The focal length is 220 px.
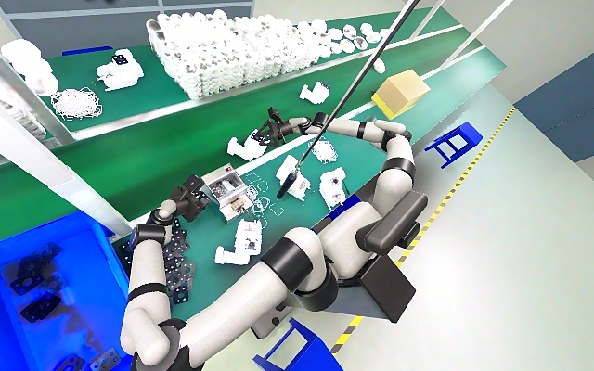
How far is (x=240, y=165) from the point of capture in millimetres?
1085

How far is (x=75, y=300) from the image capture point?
2.023ft

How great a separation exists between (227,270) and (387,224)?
69.1 cm

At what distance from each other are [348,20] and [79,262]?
102.27 inches

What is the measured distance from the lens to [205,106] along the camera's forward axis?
1.166m

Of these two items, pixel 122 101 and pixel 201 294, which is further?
pixel 122 101

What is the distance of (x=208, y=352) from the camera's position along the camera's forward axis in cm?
33.1

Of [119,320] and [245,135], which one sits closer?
[119,320]

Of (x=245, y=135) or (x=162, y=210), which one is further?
(x=245, y=135)

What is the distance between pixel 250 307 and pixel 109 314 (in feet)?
1.839

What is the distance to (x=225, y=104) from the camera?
1.214 meters

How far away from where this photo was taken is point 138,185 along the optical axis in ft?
2.938

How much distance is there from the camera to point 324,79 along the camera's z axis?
1608mm

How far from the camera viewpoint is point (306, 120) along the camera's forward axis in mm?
847

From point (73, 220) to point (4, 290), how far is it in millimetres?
306

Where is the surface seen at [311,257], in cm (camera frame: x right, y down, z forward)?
(2.6, 13.1, 40.4)

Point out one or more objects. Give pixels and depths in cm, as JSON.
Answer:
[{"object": "grey box", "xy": [233, 210], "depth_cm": 88.7}]

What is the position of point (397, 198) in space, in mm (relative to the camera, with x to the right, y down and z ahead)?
(246, 31, 541)
